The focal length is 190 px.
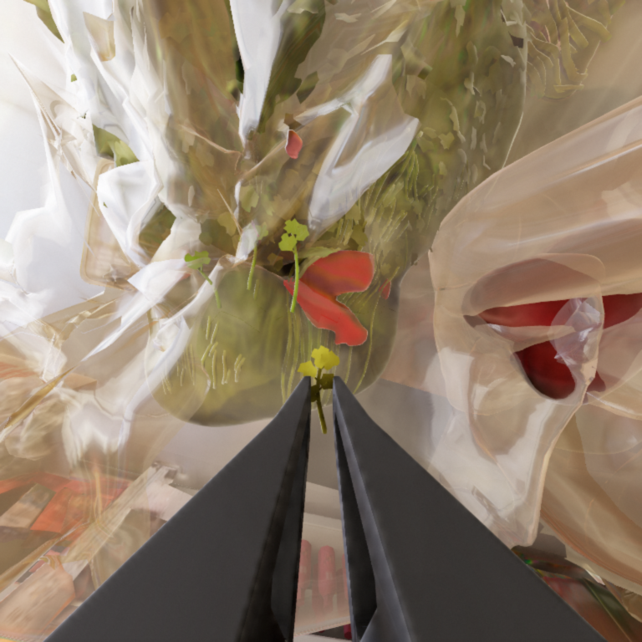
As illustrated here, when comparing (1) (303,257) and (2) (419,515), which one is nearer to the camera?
(2) (419,515)

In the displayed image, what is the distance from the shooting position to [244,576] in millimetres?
21

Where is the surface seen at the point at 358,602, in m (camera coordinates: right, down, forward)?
(0.009, 0.069, 0.046)

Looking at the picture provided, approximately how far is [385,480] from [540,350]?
0.194 metres

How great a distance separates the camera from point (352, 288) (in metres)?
0.133

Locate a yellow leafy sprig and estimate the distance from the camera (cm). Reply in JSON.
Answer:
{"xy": [323, 357], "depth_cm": 8.2}

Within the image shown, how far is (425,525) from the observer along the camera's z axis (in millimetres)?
26

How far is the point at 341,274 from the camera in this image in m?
0.128

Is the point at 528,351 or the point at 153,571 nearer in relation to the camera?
the point at 153,571

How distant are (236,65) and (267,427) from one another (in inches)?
6.78

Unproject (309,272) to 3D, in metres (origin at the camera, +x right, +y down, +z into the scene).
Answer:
(-0.007, -0.032, 0.124)

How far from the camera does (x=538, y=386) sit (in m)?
0.138

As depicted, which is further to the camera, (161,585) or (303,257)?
(303,257)

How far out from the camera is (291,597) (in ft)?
0.154

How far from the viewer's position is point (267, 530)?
1.01 inches

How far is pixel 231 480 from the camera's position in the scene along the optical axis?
0.033 meters
